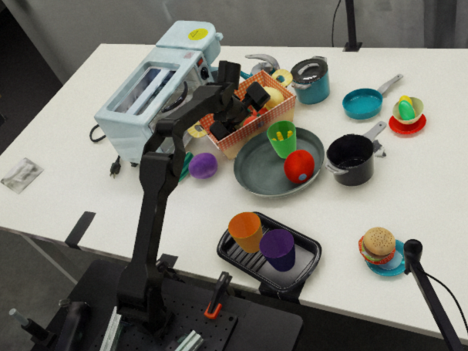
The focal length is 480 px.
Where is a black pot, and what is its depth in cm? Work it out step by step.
Location: (355, 167)
Endpoints: (330, 144), (374, 156)
Span in the image = sqrt((374 - 330)^2 + (156 - 144)^2) = 46 px
Physical span ≈ 11.6 cm
Depth = focal length * physical span / span in the image = 480 * 11.6 / 46 = 121.0 cm
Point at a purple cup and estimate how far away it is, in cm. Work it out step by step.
Location: (281, 251)
Endpoints: (277, 229), (277, 270)
Span in the image = 270 - 229 = 41 px
Physical span ≈ 9.5 cm
Depth = focal length * physical span / span in the image = 480 * 9.5 / 41 = 111.2 cm
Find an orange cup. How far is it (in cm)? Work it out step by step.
Location: (243, 234)
Endpoints: (245, 212), (245, 251)
Span in the image = 251 - 212 = 39 px
Physical span ≈ 9.4 cm
Depth = focal length * physical span / span in the image = 480 * 9.4 / 39 = 115.7 cm
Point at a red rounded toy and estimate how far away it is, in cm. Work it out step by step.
Location: (301, 171)
Endpoints: (299, 149), (299, 183)
Span in the image = 183 - 149 = 34 px
Physical span ≈ 8.6 cm
Depth = focal length * physical span / span in the image = 480 * 8.6 / 34 = 121.4 cm
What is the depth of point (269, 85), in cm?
142.6
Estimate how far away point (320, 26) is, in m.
2.052
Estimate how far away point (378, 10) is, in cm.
190.5
